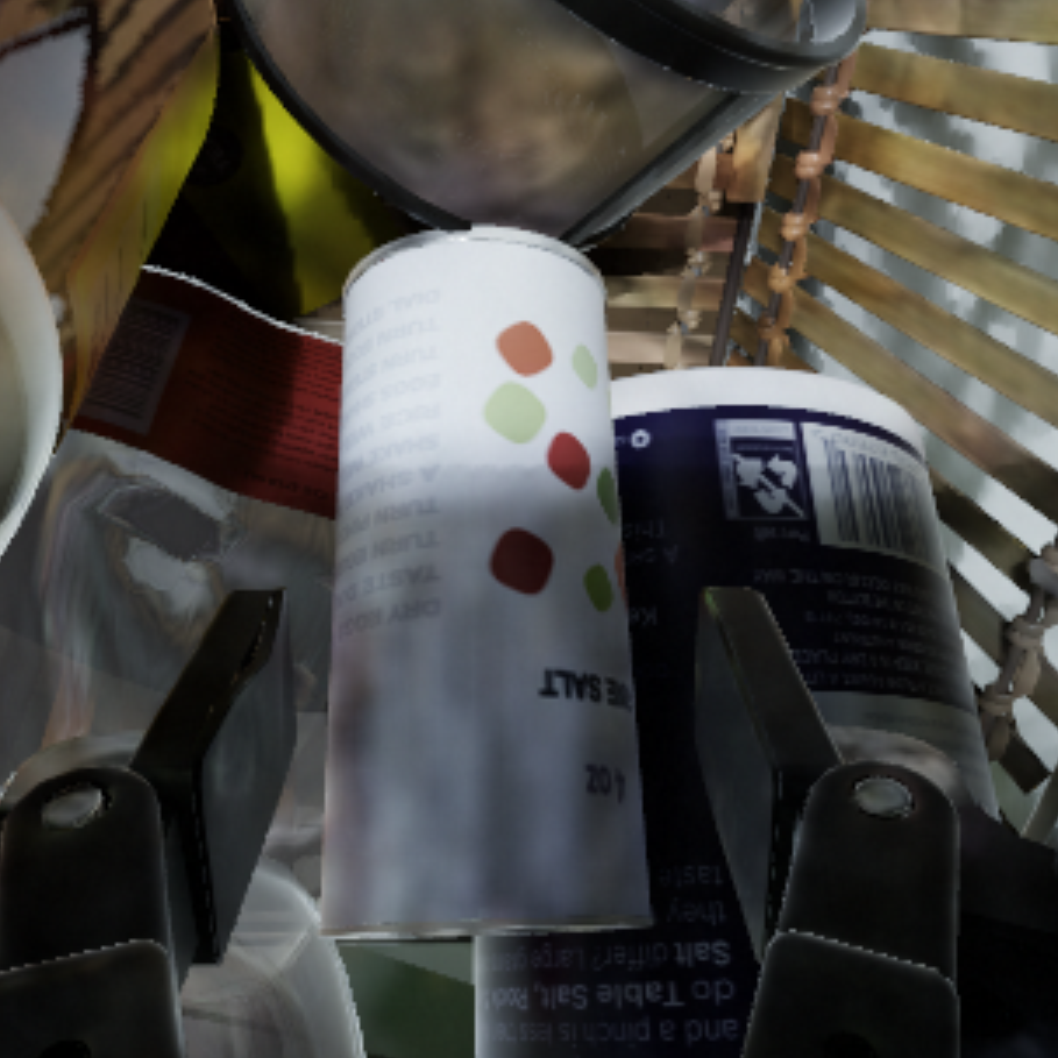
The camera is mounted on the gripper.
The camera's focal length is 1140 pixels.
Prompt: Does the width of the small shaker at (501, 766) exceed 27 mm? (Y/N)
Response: Y

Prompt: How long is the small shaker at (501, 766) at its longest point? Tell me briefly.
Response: The longest side of the small shaker at (501, 766) is approximately 88 mm.

